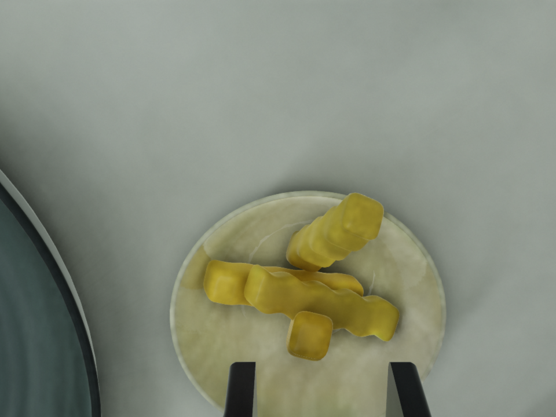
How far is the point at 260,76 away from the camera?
24.5 centimetres

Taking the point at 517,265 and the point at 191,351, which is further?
the point at 517,265

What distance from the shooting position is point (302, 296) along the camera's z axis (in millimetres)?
236

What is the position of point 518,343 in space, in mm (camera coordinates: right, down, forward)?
(86, 48, 276)

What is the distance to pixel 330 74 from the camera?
24.4cm

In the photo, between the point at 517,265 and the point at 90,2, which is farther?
the point at 517,265

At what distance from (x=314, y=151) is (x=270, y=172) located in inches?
0.64

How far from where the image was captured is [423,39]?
240 mm

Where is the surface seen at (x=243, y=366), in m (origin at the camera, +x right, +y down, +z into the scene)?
(-0.008, 0.037, 0.181)

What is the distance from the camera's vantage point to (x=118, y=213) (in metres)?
0.260

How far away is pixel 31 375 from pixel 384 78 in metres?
0.158

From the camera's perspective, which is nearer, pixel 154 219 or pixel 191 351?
pixel 191 351

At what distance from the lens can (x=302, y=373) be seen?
0.861 feet

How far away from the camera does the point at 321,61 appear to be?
243 mm

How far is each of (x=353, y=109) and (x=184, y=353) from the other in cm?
9.3

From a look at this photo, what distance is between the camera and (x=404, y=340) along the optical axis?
0.249 m

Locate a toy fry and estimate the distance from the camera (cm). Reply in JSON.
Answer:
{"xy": [308, 326], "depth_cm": 21.6}

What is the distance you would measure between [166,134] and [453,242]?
0.339ft
